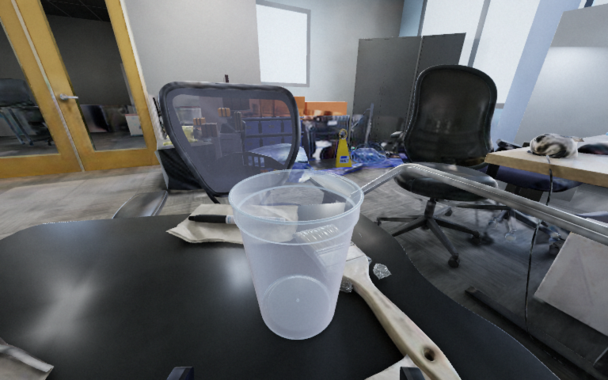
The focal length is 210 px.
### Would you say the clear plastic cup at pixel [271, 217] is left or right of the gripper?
Left.

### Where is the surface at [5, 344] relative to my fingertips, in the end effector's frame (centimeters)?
Move the gripper 20.9 centimeters left, 3.4 centimeters down and 4.5 centimeters forward.

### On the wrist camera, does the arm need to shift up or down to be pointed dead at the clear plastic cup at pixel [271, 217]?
Looks like up.

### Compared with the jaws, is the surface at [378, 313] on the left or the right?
Confirmed: right.

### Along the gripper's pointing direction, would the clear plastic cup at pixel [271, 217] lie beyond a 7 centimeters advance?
Yes.

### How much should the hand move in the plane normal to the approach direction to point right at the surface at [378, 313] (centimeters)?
Go 6.4 centimeters right and 2.9 centimeters down.

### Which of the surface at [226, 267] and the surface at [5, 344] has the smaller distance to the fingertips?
The nearer one: the surface at [226, 267].

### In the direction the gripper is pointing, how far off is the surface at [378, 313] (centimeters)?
Around 7.0 centimeters to go.

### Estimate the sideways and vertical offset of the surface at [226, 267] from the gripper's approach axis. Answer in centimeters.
To line the gripper up with the surface at [226, 267] in its own frame, it should move 8.3 centimeters left and 2.0 centimeters down.

